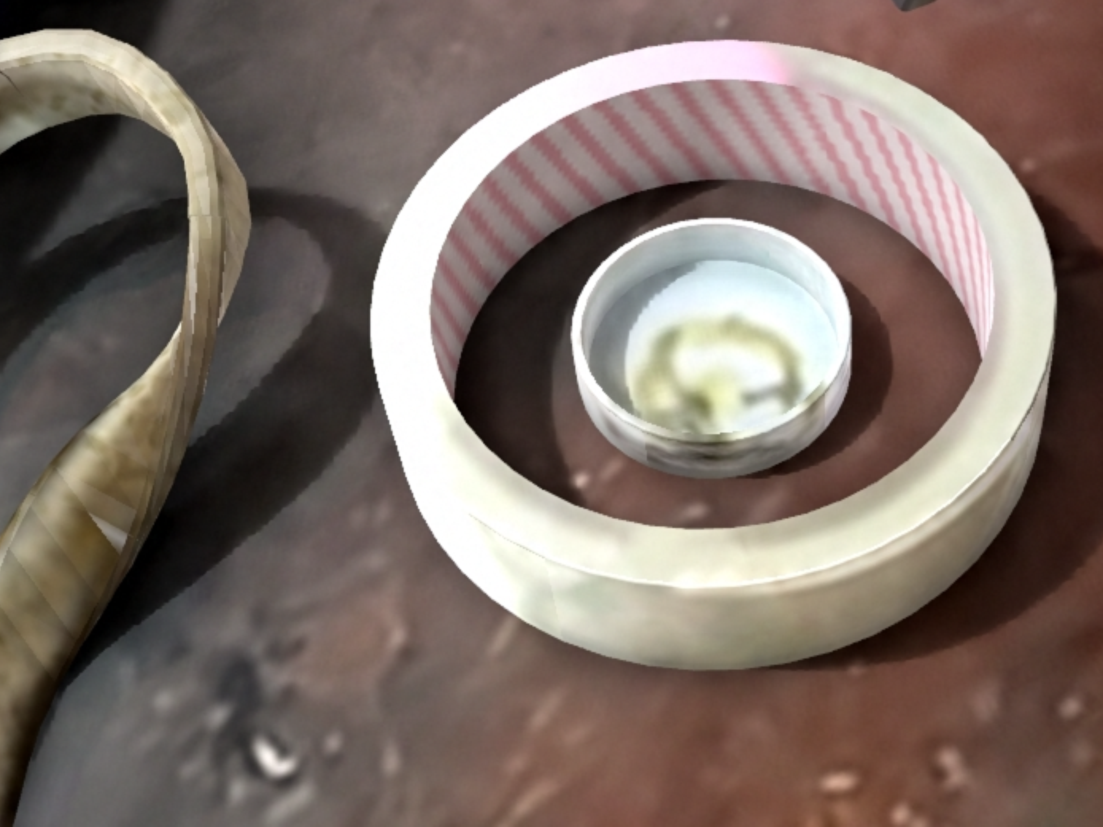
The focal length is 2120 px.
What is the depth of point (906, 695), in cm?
27.6
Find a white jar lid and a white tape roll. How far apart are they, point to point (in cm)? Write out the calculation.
White jar lid: pixel (714, 298), depth ≈ 31.6 cm
White tape roll: pixel (447, 264), depth ≈ 30.2 cm
Gap across the image ≈ 3.9 cm
Depth gap = 31.6 - 30.2 = 1.4 cm
Total distance = √(gap across the image² + depth gap²) = √(3.9² + 1.4²) = 4.1 cm
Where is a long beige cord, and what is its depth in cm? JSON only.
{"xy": [80, 563], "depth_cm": 28.8}
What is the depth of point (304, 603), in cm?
29.3
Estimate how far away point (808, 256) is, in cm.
30.8
